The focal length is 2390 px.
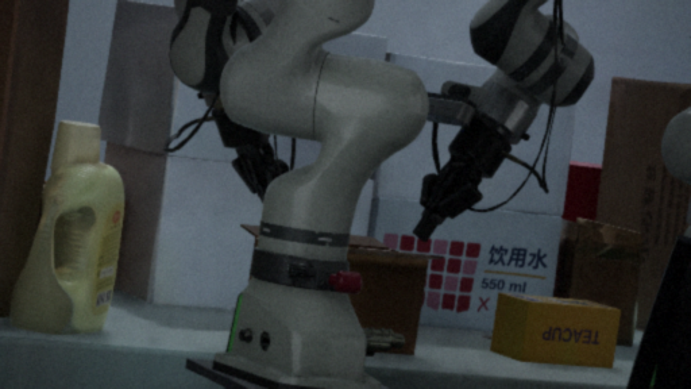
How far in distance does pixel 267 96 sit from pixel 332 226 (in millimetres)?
174

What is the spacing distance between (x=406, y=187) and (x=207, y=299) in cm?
37.4

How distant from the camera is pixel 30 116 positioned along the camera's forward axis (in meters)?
3.042

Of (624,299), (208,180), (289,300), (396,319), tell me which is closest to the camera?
(289,300)

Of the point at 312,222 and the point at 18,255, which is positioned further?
the point at 18,255

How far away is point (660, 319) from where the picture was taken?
2554 millimetres

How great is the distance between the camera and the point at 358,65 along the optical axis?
2.876m

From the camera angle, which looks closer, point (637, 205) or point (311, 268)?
point (311, 268)

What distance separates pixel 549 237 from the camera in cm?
381.2

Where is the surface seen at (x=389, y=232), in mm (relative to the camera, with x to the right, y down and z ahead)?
(67, 59, 3679)

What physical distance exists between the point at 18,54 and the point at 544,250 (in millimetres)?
1156

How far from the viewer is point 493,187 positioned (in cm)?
376.9

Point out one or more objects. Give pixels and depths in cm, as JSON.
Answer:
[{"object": "yellow plastic jug", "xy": [64, 281], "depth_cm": 305.1}, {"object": "yellow product carton", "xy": [524, 332], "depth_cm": 344.4}]

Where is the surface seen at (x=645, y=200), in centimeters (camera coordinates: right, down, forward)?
(52.0, 1.1, 414.2)

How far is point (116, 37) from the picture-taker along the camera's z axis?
12.090 ft

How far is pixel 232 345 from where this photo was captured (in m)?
2.912

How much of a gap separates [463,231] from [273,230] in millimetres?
895

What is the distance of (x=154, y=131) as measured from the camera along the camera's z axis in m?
3.548
